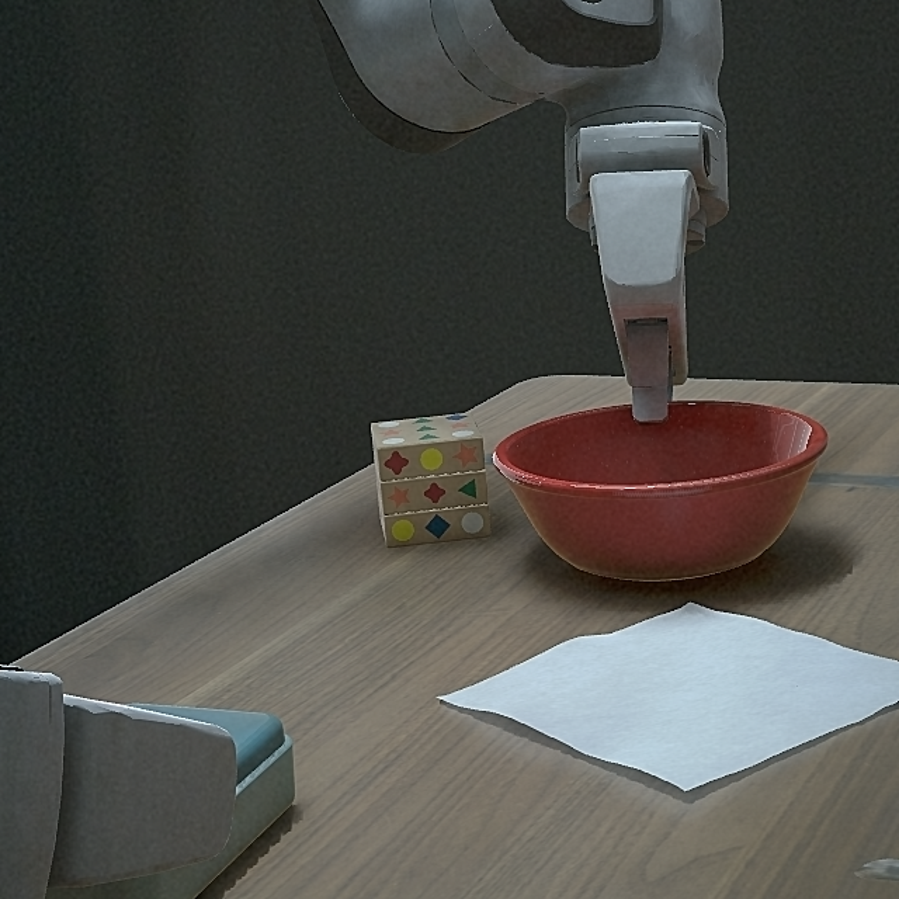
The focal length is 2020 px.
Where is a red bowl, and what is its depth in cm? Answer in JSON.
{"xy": [669, 492], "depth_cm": 92.8}
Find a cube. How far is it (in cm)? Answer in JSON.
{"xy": [440, 488], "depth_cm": 106.3}
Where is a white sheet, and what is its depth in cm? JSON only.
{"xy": [681, 693], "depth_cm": 83.6}
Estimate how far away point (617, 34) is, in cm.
103.3
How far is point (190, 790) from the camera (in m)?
0.571
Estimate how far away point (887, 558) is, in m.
0.985
